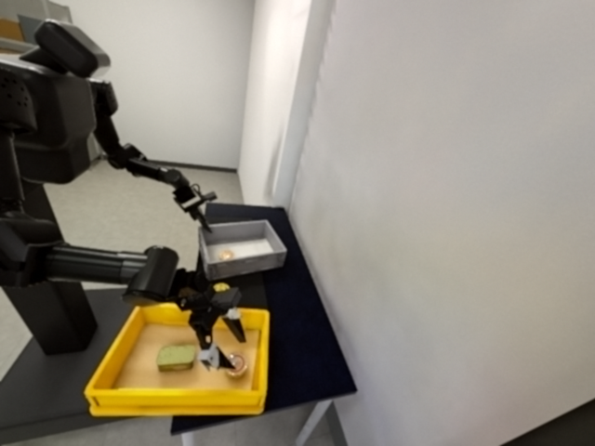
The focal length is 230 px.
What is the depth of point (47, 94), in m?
0.571
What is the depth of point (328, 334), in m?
0.958
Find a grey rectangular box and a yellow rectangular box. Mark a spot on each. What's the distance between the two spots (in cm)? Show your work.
Grey rectangular box: at (226, 231), depth ≈ 129.1 cm
Yellow rectangular box: at (103, 396), depth ≈ 58.4 cm
Difference in the image plane ≈ 40.6 cm
Depth difference = 129.1 − 58.4 = 70.7 cm
Straight-line distance = √(difference in the image plane² + depth difference²) = √(40.6² + 70.7²) = 81.5 cm
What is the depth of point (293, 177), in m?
1.701
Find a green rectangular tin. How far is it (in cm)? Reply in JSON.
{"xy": [172, 353], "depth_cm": 72.2}
